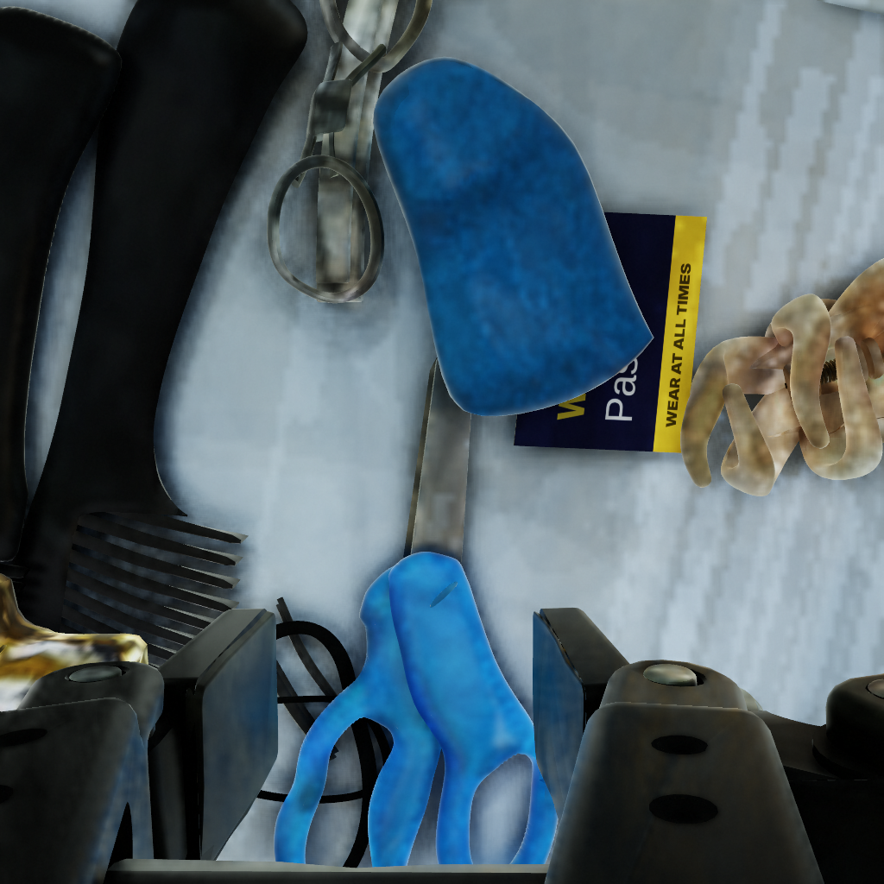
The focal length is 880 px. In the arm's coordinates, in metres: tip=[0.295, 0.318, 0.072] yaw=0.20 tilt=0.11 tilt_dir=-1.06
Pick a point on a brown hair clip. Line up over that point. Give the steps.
Brown hair clip: pixel (839, 382)
Where the gripper would land: (407, 569)
Gap right in the image ≈ 0.080 m
Gap up in the image ≈ 0.040 m
Image right, in the arm's axes = (cos(yaw), sin(yaw)) = (cos(0.20), sin(0.20)) = (0.980, 0.199)
Image up, in the arm's axes = (-sin(yaw), cos(yaw)) = (-0.199, 0.980)
Move = gap right × image right + gap up × image up = 0.080 × (0.980, 0.199) + 0.040 × (-0.199, 0.980) = (0.070, 0.055) m
Goal = tip + move = (0.295, 0.318) + (0.070, 0.055) = (0.365, 0.373) m
Distance to move = √(0.070² + 0.055²) = 0.089 m
Already lined up (within 0.02 m)? 0.089 ≥ 0.02, so no
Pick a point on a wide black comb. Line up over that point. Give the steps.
Wide black comb: pixel (158, 202)
Where the gripper would land: (407, 569)
Gap right in the image ≈ -0.052 m
Gap up in the image ≈ 0.076 m
Image right, in the arm's axes = (cos(yaw), sin(yaw)) = (cos(0.20), sin(0.20)) = (0.980, 0.199)
Image up, in the arm's axes = (-sin(yaw), cos(yaw)) = (-0.199, 0.980)
Move = gap right × image right + gap up × image up = -0.052 × (0.980, 0.199) + 0.076 × (-0.199, 0.980) = (-0.066, 0.064) m
Goal = tip + move = (0.295, 0.318) + (-0.066, 0.064) = (0.229, 0.382) m
Distance to move = √((-0.066)² + 0.064²) = 0.092 m
Already lined up (within 0.02 m)? 0.092 ≥ 0.02, so no
